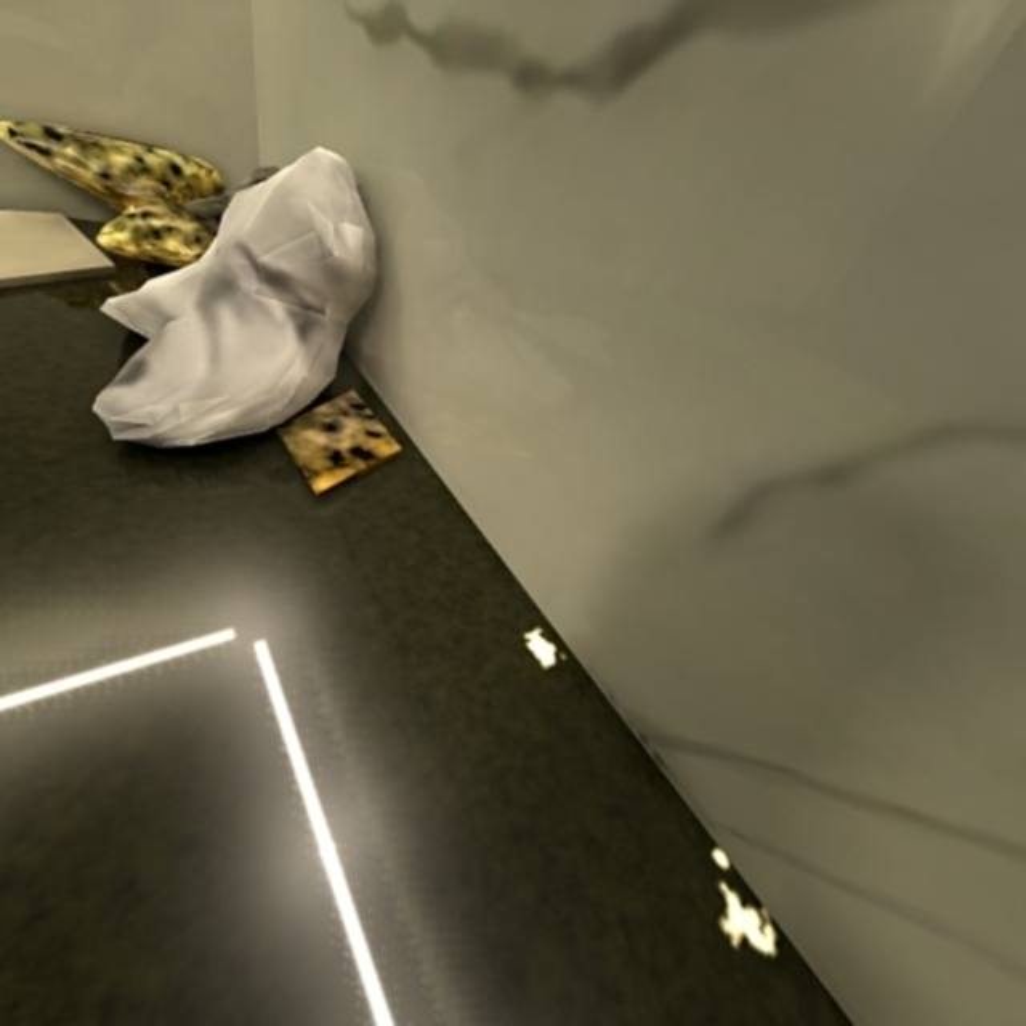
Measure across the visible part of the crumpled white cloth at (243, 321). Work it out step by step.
Actual size ≈ 16.5 cm
Edge pixels: (110, 431), (368, 219)
Size in the image = √((368 − 110)² + (431 − 219)²) = 334 px
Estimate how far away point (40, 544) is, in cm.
17.4
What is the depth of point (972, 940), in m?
0.109
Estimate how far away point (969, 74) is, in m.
0.084
